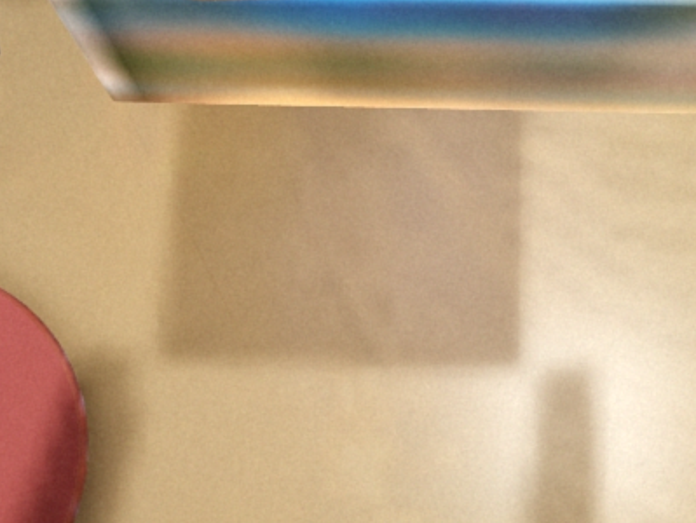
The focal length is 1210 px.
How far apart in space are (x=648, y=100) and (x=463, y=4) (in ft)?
0.10

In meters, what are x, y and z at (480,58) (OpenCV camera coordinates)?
(0.014, -0.022, 0.128)

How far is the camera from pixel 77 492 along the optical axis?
0.904 ft

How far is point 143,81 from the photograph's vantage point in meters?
0.14

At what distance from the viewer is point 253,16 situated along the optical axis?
0.12 metres

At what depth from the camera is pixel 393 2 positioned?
0.385ft

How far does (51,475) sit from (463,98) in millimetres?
172

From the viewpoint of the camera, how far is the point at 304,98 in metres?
0.14

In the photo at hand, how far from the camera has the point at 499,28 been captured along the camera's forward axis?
12.1 centimetres

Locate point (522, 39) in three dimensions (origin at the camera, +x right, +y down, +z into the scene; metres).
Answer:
(0.018, -0.023, 0.123)

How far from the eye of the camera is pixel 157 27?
12.6 centimetres

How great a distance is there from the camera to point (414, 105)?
0.14 meters

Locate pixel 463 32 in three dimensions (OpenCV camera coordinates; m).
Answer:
(0.012, -0.024, 0.123)

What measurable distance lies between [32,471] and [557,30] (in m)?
0.19

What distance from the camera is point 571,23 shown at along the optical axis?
119 mm
